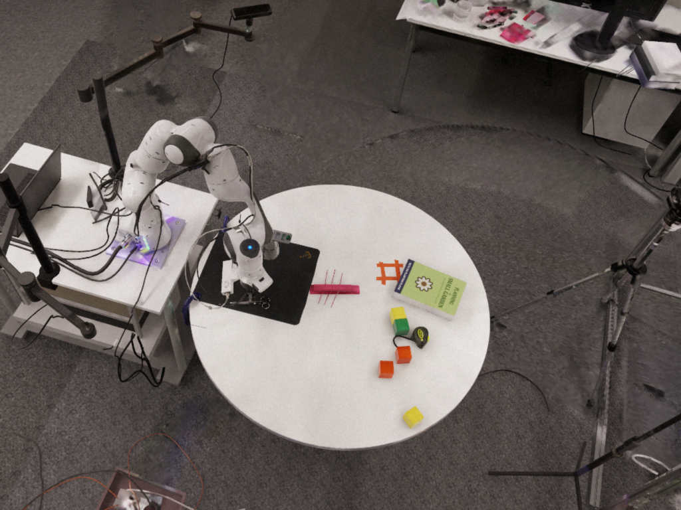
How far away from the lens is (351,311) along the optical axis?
2460mm

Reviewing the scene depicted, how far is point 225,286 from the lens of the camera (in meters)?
2.221

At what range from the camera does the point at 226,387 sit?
223.1cm

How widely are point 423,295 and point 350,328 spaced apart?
1.055 feet

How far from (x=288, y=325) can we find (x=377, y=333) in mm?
342

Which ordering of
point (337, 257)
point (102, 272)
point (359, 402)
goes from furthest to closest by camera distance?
point (337, 257) > point (102, 272) > point (359, 402)

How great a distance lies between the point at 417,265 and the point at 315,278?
0.422m

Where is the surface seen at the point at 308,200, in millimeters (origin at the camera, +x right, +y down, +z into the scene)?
(-142, -238, 2752)

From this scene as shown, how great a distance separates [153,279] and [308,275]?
0.601 meters

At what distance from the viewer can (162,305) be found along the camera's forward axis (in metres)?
2.359

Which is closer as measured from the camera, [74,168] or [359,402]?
[359,402]

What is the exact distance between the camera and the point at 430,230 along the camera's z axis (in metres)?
2.732

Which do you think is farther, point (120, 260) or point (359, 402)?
point (120, 260)

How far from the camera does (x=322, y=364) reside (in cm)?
232.0

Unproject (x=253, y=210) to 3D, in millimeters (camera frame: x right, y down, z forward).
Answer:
(-300, -155, 2167)

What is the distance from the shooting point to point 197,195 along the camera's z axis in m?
2.676

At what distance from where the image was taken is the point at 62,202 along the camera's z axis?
2584 mm
